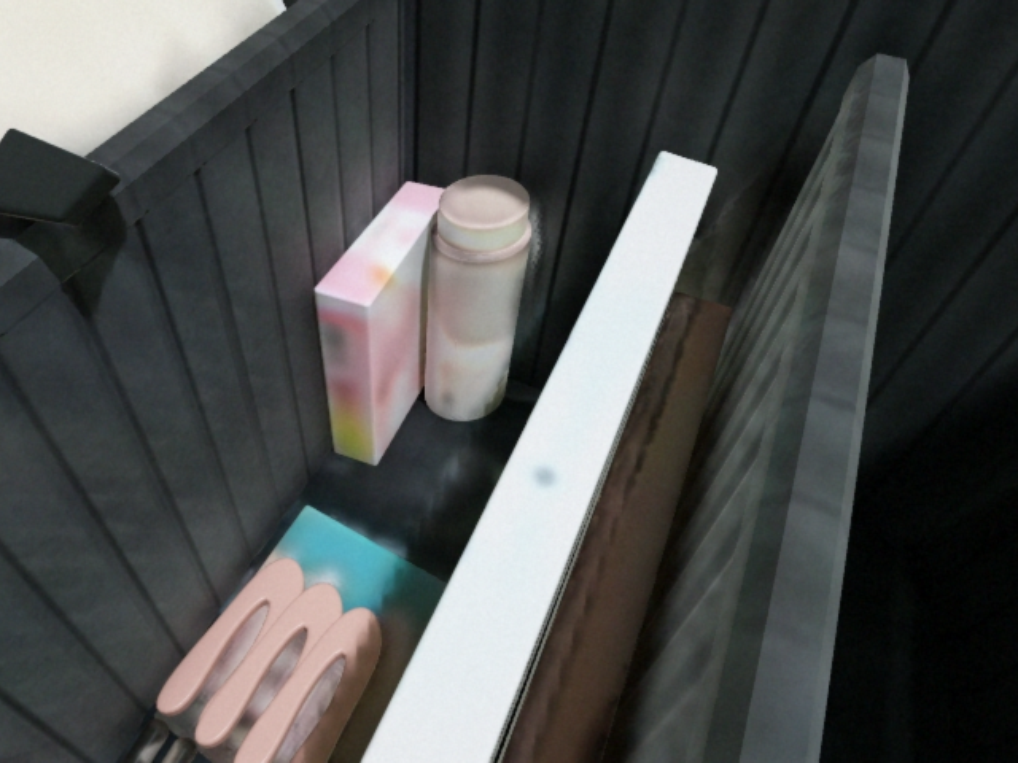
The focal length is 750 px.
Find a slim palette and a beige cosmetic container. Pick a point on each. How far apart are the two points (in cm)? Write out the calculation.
Slim palette: pixel (487, 647), depth ~ 9.7 cm
Beige cosmetic container: pixel (482, 286), depth ~ 20.2 cm
Gap in the image plane ~ 6.0 cm
Depth gap = 20.2 - 9.7 = 10.5 cm
Straight-line distance = sqrt(gap in the image plane**2 + depth gap**2) = sqrt(6.0**2 + 10.5**2) = 12.1 cm
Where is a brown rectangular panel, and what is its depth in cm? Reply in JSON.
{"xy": [646, 449], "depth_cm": 13.9}
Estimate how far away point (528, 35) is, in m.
0.176
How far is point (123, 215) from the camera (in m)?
0.117
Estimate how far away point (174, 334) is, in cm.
14.2
